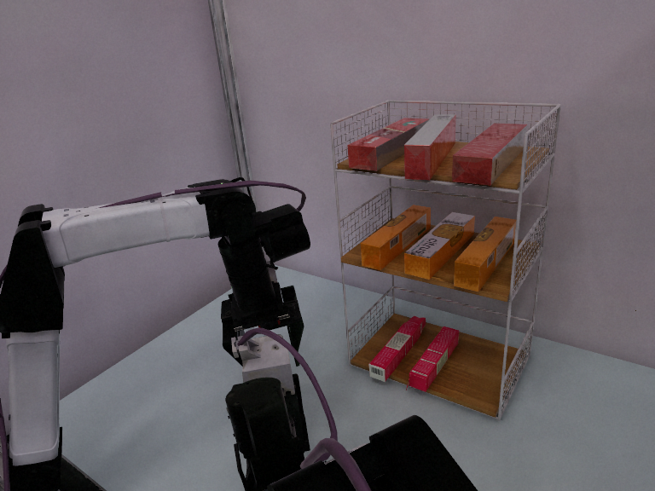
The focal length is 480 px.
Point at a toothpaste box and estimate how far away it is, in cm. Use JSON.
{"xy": [430, 155], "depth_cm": 67.2}
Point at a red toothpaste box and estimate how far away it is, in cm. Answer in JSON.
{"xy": [478, 156], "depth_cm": 64.2}
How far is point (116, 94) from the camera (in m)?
0.989
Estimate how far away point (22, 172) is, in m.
0.874
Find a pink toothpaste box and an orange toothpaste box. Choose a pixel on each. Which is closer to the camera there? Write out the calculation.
Pink toothpaste box: pixel (430, 357), depth ~ 91.1 cm
Orange toothpaste box: pixel (475, 262), depth ~ 71.9 cm
Depths: 71.9 < 91.1
Closer: orange toothpaste box
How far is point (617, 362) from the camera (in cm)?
92.0
